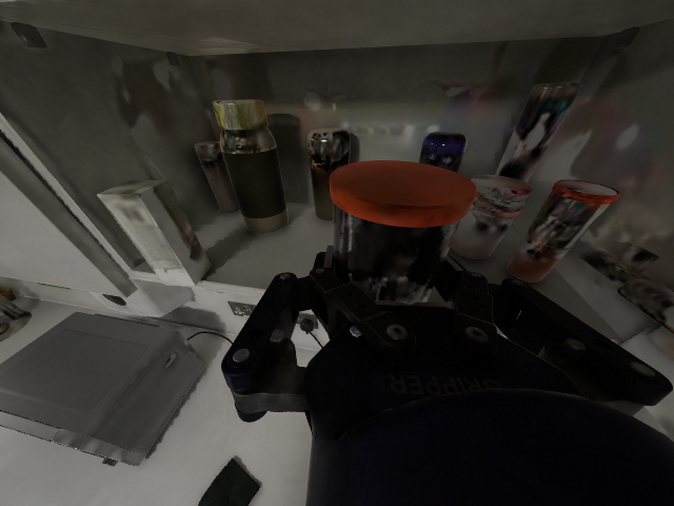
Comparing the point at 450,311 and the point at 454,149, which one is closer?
the point at 450,311

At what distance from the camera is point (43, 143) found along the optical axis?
0.642ft

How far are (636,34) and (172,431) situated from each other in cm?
125.1

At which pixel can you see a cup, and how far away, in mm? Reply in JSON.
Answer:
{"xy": [539, 241], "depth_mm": 226}

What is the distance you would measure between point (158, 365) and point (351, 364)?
830 mm

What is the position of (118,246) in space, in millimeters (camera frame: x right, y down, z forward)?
(-279, -9, 262)

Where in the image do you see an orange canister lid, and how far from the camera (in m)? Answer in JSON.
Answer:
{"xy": [388, 185], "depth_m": 0.102}

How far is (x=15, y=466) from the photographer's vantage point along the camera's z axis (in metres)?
0.611

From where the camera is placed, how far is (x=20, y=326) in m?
0.981

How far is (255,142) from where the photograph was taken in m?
0.270

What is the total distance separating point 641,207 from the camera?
0.627 feet

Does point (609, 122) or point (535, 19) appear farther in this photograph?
point (609, 122)

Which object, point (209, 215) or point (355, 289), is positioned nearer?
point (355, 289)

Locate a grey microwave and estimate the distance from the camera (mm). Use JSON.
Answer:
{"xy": [113, 370], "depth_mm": 580}

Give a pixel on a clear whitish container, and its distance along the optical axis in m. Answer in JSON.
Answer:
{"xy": [154, 205], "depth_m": 0.198}

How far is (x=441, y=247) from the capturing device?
0.103m

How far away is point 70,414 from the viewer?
0.500 meters

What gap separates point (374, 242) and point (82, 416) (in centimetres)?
84.8

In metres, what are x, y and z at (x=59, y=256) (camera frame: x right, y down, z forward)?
(-0.347, 0.005, 0.257)

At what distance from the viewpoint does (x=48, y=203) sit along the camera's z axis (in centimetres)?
21.4

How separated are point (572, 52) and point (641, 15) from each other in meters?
0.093
